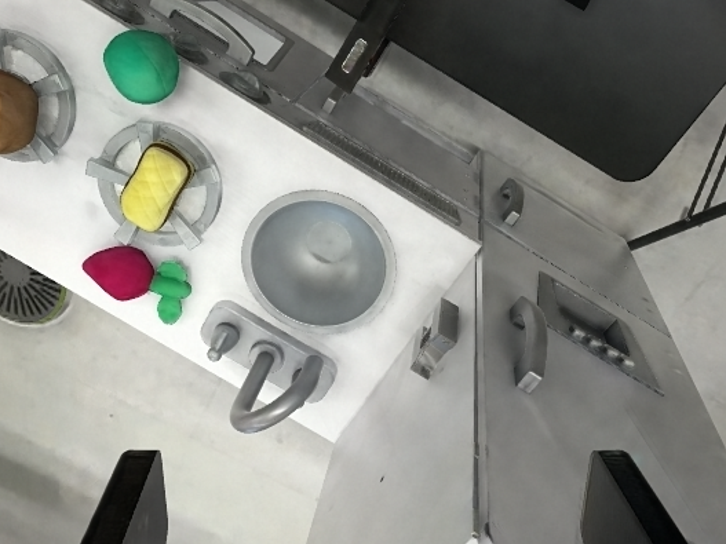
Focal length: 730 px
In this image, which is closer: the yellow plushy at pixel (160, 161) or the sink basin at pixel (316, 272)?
The yellow plushy
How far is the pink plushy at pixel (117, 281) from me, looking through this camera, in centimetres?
75.5 cm
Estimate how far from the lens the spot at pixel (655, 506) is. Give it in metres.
0.128 m
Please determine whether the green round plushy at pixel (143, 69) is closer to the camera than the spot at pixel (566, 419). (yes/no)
No
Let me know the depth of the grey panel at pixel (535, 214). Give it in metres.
0.946 m
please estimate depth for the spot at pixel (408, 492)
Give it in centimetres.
52.2 cm
